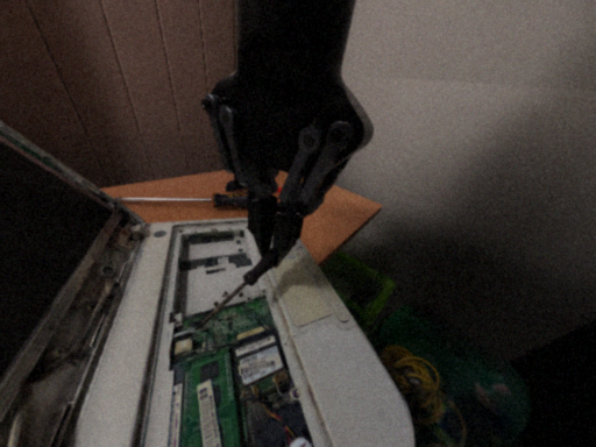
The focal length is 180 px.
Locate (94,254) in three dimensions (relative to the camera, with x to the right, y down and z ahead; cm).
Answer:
(-15.9, 2.4, 14.0)

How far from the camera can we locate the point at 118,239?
0.548ft

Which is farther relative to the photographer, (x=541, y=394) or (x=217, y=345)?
(x=541, y=394)

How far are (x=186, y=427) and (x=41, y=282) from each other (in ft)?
0.39

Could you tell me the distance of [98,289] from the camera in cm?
12.9

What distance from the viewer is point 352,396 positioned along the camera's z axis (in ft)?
0.38

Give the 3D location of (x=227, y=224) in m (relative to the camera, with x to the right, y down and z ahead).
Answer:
(-0.099, 0.001, 0.251)

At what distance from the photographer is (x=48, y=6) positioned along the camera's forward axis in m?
0.29

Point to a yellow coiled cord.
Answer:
[387,361]

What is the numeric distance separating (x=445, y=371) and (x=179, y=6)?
4.342 ft

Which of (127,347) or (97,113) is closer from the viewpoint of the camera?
(127,347)

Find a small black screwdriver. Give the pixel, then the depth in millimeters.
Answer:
(260, 270), 142 millimeters

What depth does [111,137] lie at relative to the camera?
1.320 feet

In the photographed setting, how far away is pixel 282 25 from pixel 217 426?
0.618 feet

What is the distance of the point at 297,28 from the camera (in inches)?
2.45

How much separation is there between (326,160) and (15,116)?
0.57 metres

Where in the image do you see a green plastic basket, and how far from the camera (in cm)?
(369, 318), 64.7 cm

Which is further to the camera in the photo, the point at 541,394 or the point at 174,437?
the point at 541,394

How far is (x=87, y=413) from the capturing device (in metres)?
0.09

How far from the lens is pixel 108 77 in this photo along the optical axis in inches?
14.27
